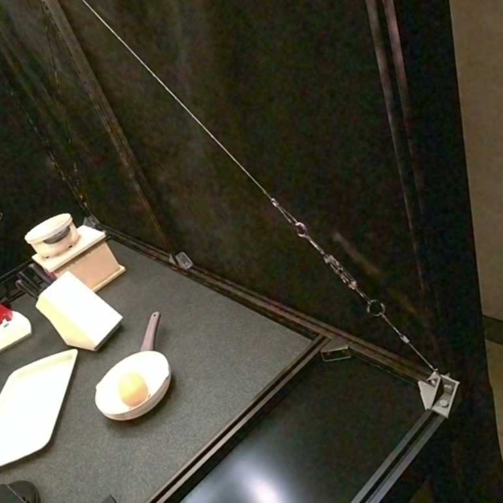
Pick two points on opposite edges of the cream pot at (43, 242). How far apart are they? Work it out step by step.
Real size ≈ 10.3 cm
Edge pixels: (32, 246), (74, 225)
Size in the image = √((74 - 32)² + (246 - 225)²) = 47 px
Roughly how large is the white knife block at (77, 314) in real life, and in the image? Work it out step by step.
Real size ≈ 14.4 cm
Edge pixels: (47, 288), (106, 340)
Size in the image = √((106 - 47)² + (340 - 288)²) = 79 px
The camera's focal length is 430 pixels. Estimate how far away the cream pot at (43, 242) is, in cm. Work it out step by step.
Depth = focal length · real size / size in the image = 430 · 10.3 / 47 = 94.2 cm
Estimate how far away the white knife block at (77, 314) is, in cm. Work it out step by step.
Depth = focal length · real size / size in the image = 430 · 14.4 / 79 = 78.4 cm
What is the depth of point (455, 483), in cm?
54.3
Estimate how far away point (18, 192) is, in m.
1.274
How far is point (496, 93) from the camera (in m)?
0.975
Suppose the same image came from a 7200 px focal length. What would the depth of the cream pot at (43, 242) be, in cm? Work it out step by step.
Depth = focal length · real size / size in the image = 7200 · 10.3 / 47 = 1577.9 cm
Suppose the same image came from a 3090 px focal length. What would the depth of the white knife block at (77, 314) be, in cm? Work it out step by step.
Depth = focal length · real size / size in the image = 3090 · 14.4 / 79 = 563.2 cm
